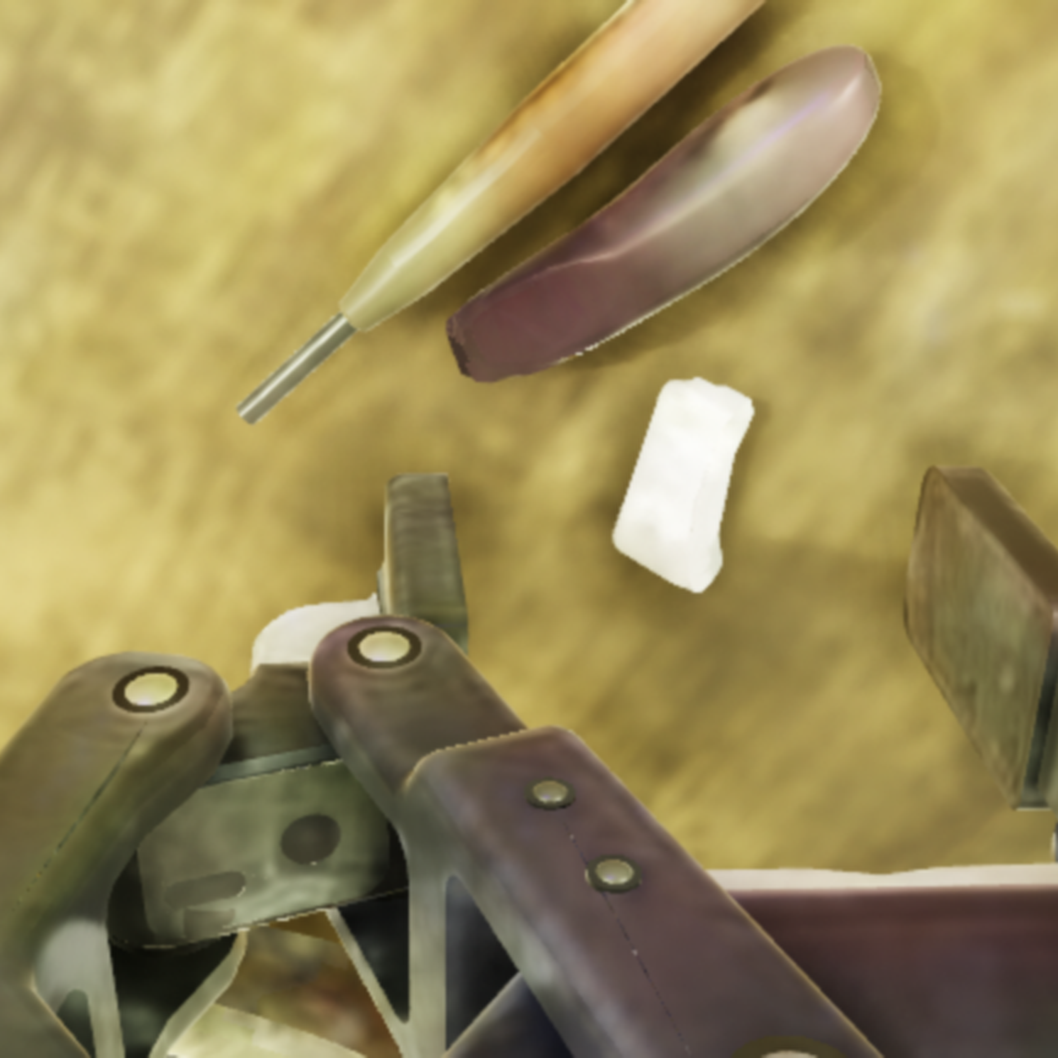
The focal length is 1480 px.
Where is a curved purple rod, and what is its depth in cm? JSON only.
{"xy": [633, 251], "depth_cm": 14.4}
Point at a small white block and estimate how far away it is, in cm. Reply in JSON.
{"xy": [677, 530], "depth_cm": 16.6}
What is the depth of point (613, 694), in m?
0.18
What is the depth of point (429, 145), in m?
0.15
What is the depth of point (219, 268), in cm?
15.9
